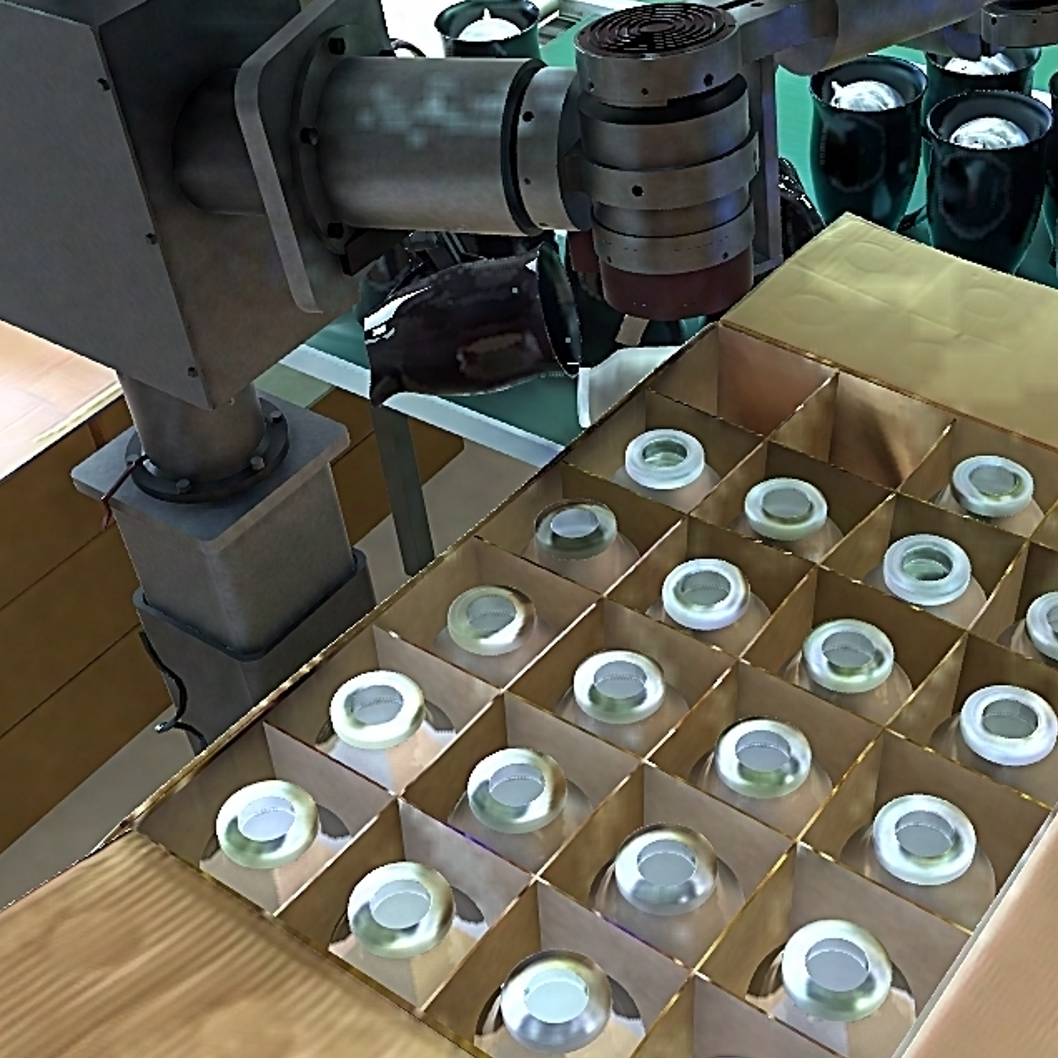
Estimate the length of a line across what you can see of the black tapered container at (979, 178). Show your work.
True span ≈ 12.3 cm
Endpoints: (928, 171), (1044, 187)
Span in pixels = √((1044 − 928)² + (187 − 171)²) = 117 px
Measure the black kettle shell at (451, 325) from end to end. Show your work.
True span ≈ 21.2 cm
Endpoints: (364, 336), (577, 310)
Span in pixels = √((577 − 364)² + (336 − 310)²) = 215 px
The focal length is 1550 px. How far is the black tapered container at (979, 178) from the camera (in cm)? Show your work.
Distance = focal length × true span / span in pixels = 1550 × 12.3 / 117 = 162.9 cm
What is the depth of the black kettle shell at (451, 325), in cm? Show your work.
Distance = focal length × true span / span in pixels = 1550 × 21.2 / 215 = 152.8 cm
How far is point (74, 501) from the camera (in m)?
2.080
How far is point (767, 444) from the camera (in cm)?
116.7
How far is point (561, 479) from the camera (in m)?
1.163
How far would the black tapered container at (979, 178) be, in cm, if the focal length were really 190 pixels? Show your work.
Distance = focal length × true span / span in pixels = 190 × 12.3 / 117 = 20.0 cm
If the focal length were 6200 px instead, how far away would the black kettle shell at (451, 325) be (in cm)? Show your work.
Distance = focal length × true span / span in pixels = 6200 × 21.2 / 215 = 611.3 cm
